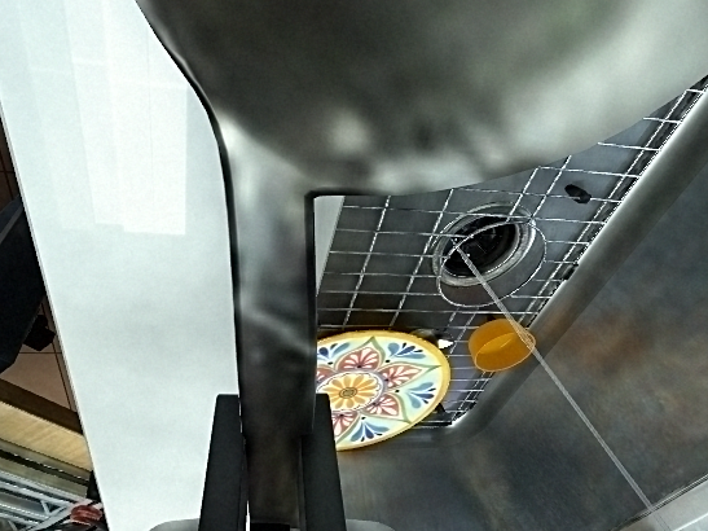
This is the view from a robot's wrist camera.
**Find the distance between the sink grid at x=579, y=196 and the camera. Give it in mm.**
463 millimeters

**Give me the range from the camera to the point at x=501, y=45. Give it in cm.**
4.9 centimeters

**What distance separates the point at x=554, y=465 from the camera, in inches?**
23.0 inches

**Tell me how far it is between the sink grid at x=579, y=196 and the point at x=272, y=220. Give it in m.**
0.469 meters

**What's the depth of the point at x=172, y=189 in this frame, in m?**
0.105 meters

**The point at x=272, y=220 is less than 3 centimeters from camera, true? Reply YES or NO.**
NO

